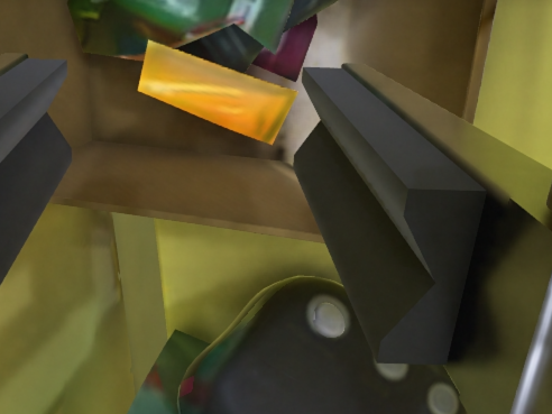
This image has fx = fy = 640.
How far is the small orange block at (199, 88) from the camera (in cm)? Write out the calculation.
Physical span ~ 3.8 cm
Endpoints: (142, 68), (284, 118)
Span in pixels = sqrt((284 - 142)**2 + (118 - 68)**2) = 151 px
Depth = focal length * physical span / span in pixels = 640 * 3.8 / 151 = 16.1 cm
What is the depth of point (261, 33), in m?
0.152
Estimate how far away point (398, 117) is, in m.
0.087
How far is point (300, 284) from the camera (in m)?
0.181
